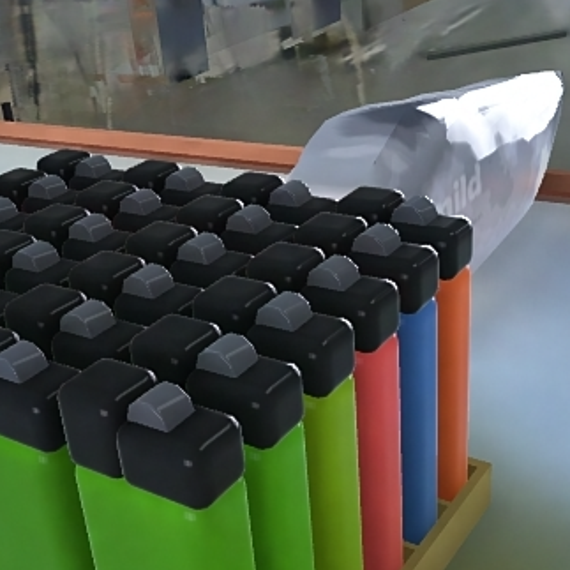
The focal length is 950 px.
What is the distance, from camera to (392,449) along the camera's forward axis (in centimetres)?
13.9

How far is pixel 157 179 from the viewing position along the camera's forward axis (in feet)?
0.570

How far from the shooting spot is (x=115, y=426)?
0.338 ft

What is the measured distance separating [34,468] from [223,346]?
0.092 feet

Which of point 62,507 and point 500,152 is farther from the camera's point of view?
point 500,152

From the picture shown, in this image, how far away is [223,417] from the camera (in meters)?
0.103

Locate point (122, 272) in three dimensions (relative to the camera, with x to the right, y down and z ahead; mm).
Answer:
(-23, -2, 135)

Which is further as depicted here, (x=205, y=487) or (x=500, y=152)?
(x=500, y=152)

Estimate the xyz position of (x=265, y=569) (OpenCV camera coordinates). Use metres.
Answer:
(-0.002, 0.036, 0.118)

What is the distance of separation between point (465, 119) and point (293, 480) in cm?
16.1

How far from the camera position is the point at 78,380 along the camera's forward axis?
0.349 ft

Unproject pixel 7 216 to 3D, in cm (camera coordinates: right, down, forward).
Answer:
(-4.9, -1.2, 16.6)

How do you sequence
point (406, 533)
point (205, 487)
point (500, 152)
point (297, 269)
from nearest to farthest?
1. point (205, 487)
2. point (297, 269)
3. point (406, 533)
4. point (500, 152)

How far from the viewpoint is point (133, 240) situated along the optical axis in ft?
0.477

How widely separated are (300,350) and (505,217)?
0.173 m

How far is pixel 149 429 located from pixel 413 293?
50 mm

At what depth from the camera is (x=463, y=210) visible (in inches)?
9.81

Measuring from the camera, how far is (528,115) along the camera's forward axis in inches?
11.34

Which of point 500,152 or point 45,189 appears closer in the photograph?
point 45,189

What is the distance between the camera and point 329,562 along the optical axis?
131 mm

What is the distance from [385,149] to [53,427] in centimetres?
14.1

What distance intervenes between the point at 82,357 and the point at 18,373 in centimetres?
1.1

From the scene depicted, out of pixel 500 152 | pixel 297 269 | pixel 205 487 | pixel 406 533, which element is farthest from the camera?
pixel 500 152
